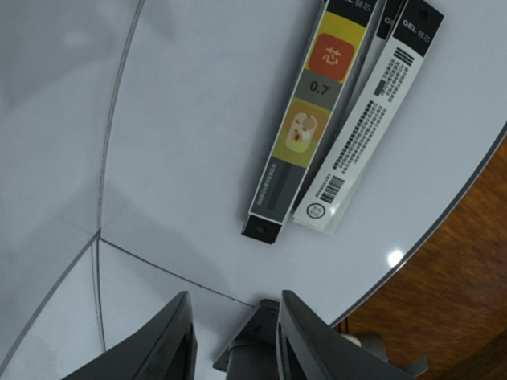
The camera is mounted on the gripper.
- how far do my fingers have to go to hit the surface at (35, 172), each way
- Should be 11.7cm to the left, 4.5cm up and 5.1cm forward.
- Which direction and how far sideways to align the fingertips with the refill packet at (394, 6)?
- Roughly 9.6cm to the right for the refill packet at (394, 6).
- Which way is the white refill packet at (390, 92) from the fingertips, left or right, and how far?
- Probably 9.5cm to the right.
- Which way is the yellow black refill packet at (280, 167), left or right of the gripper jaws?
- right
- Compute the lateral displacement of the surface at (149, 133) from the center of the fingertips.
- 6.2cm to the left or so.
- How far are the pincers' tips from the surface at (12, 175)?
- That's about 13.1cm.
- How far past the fingertips, in the pointing direction, is the white refill packet at (390, 92)?
- 7.4cm from the fingertips.
